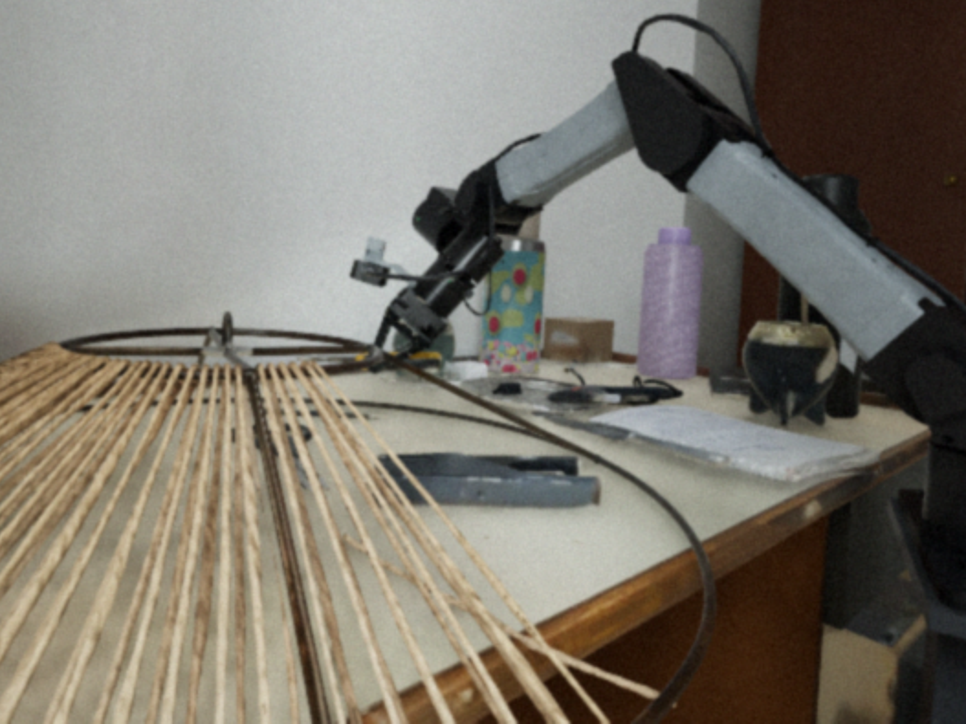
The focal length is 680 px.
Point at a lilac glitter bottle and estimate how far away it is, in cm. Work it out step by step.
Location: (662, 292)
Opposite edges: (665, 379), (674, 243)
Span in the image = √((674 - 665)² + (379 - 243)²) = 136 px
Physical span ≈ 21.5 cm
Distance = focal length × physical span / span in the image = 680 × 21.5 / 136 = 107.5 cm
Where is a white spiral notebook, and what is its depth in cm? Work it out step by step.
Location: (752, 442)
Opposite edges: (604, 414), (841, 469)
Span in the image = √((841 - 604)² + (469 - 414)²) = 243 px
Physical span ≈ 22.7 cm
Distance = focal length × physical span / span in the image = 680 × 22.7 / 243 = 63.5 cm
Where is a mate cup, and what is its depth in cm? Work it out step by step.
Location: (783, 374)
Opposite edges: (790, 323), (790, 417)
Span in the image = 417 - 323 = 94 px
Physical span ≈ 10.8 cm
Distance = focal length × physical span / span in the image = 680 × 10.8 / 94 = 78.1 cm
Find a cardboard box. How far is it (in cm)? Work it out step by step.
Location: (576, 330)
Opposite edges: (544, 340), (611, 340)
Span in the image = 611 - 544 = 67 px
Physical span ≈ 12.4 cm
Distance = focal length × physical span / span in the image = 680 × 12.4 / 67 = 125.9 cm
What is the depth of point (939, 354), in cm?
42.3
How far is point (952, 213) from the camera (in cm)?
147.1
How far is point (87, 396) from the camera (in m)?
0.328
